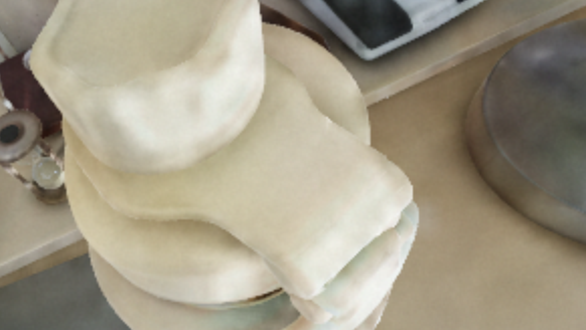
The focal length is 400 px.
please estimate depth for pixel (288,252)
In centimeters, please. Number only.

6.9

So how far away from us is pixel (584,184) in this picture (centimeters)? Number only.

31.6

In this picture, how far from the camera is pixel (562,137) (centimeters)? Number only.

33.3

What distance separates pixel (17,186) from the camera (centimeters)? Number only.

30.9

Pixel (514,25) farther than pixel (166,93) by (centimeters)? Number only.

34.2

How much distance separates the camera from pixel (437,256) (centimeters)? Number only.

32.0

